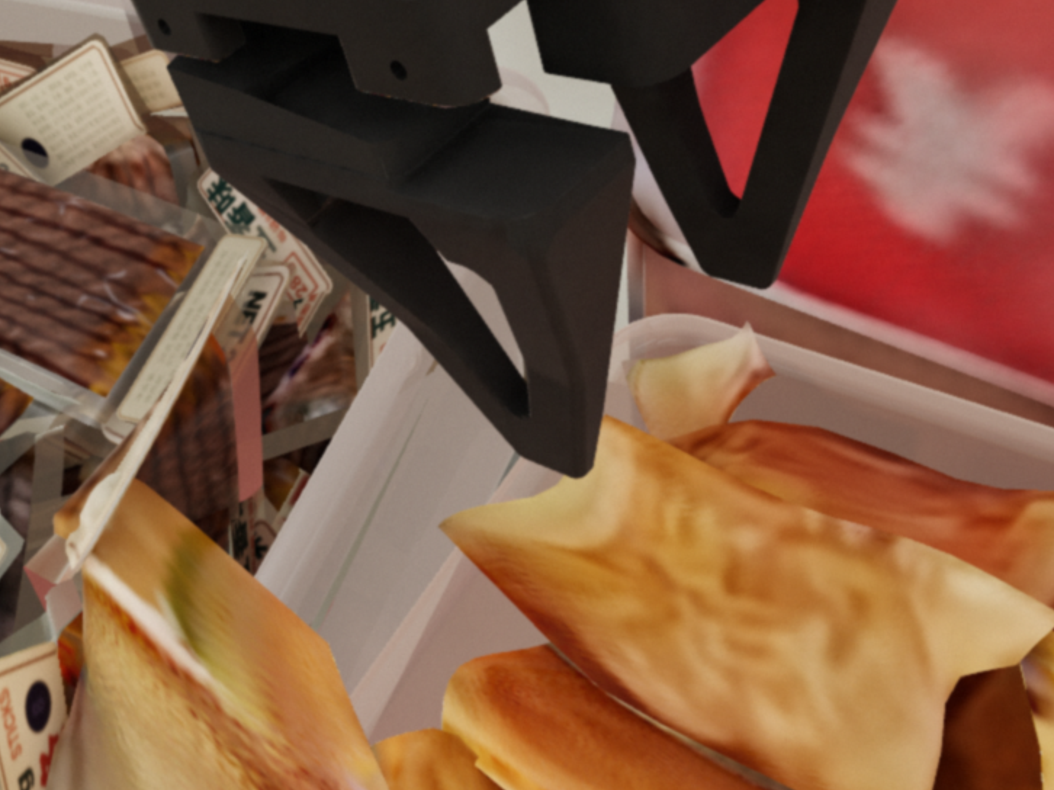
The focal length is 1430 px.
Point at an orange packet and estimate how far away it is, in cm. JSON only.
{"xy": [667, 577], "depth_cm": 31.1}
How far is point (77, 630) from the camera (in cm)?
29.8
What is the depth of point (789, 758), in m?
0.29
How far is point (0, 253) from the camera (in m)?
0.41
